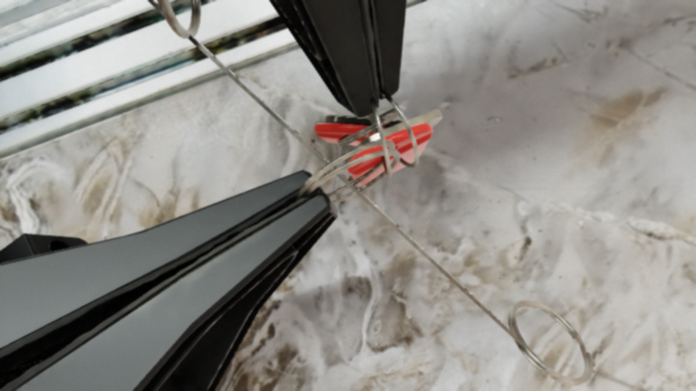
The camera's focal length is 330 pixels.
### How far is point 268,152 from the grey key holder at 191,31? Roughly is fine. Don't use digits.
Thirteen centimetres

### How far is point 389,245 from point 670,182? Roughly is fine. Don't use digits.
Seventeen centimetres

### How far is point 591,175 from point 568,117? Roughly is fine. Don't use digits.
Four centimetres

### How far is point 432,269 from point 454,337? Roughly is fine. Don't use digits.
Five centimetres

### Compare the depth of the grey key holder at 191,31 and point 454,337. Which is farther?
Point 454,337

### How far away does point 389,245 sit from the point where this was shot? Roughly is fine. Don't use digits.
Twenty-one centimetres

